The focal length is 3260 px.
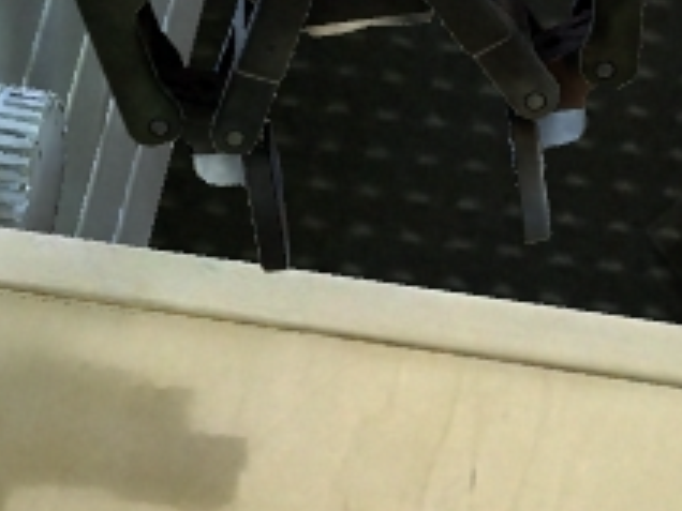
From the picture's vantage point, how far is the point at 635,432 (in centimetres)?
91.6

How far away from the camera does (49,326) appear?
3.083 feet

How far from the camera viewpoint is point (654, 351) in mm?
926

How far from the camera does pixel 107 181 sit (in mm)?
1442

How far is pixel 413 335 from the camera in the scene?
3.054ft

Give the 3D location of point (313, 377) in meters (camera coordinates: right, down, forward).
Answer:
(-0.008, 0.035, 0.928)

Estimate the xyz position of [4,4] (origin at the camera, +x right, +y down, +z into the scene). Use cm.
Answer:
(-12.5, -9.3, 120.8)

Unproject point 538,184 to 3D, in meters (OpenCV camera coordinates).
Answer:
(0.049, -0.018, 0.814)

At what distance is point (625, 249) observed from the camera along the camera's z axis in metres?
1.73

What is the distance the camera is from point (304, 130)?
1.78 m

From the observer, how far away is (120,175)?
1469mm

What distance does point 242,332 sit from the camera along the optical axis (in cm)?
93.6
